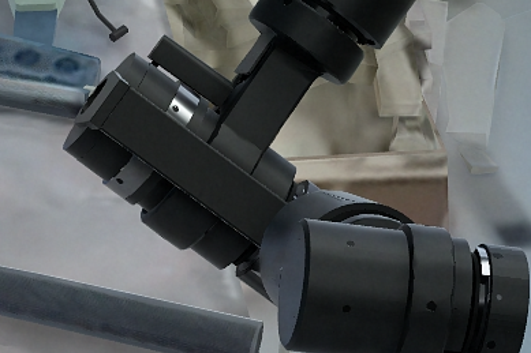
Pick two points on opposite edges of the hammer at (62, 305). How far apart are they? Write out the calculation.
Actual size ≈ 3.2 cm
Endpoints: (58, 328), (69, 279)
Size in pixels = √((69 - 58)² + (328 - 279)²) = 50 px
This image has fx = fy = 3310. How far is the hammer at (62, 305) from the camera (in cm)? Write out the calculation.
Distance from the camera = focal length · actual size / size in pixels = 3310 · 3.2 / 50 = 211.8 cm
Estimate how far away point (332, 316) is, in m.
1.455
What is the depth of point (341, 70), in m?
1.773
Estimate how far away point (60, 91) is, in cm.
228.4
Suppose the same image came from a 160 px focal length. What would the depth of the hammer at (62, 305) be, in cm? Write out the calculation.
Distance from the camera = focal length · actual size / size in pixels = 160 · 3.2 / 50 = 10.2 cm
